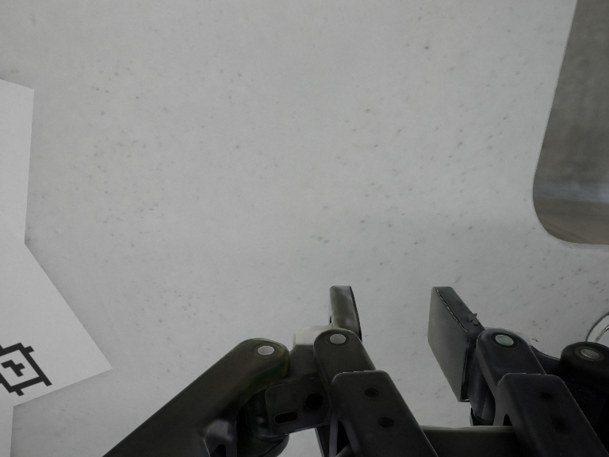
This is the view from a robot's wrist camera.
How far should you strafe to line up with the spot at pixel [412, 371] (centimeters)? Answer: right 4.4
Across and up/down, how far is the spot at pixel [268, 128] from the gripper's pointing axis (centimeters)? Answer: left 4.8, then up 5.3
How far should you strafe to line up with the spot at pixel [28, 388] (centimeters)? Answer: left 20.8
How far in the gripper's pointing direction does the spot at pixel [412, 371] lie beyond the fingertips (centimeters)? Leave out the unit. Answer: 13.0
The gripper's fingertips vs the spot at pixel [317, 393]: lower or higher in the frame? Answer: higher
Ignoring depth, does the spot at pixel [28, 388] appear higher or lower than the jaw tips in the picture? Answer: lower
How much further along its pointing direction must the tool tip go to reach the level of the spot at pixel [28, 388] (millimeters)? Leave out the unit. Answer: 123
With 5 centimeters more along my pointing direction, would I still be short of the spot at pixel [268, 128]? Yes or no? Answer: yes
